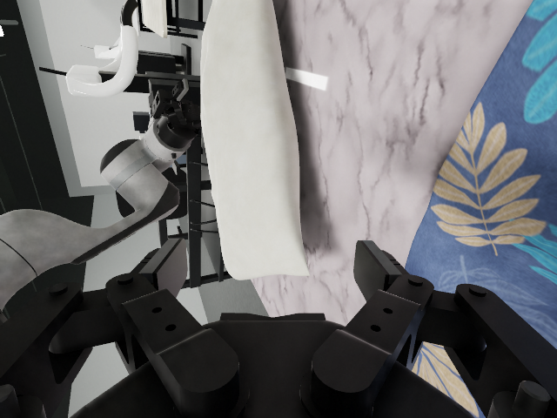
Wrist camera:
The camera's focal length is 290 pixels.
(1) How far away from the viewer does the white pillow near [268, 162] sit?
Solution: Somewhere near 32.1 cm.
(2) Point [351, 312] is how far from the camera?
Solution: About 33.2 cm from the camera.
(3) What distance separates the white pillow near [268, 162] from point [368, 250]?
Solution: That's roughly 21.1 cm.
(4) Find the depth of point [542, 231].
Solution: Point [542, 231] sits about 15.1 cm away.
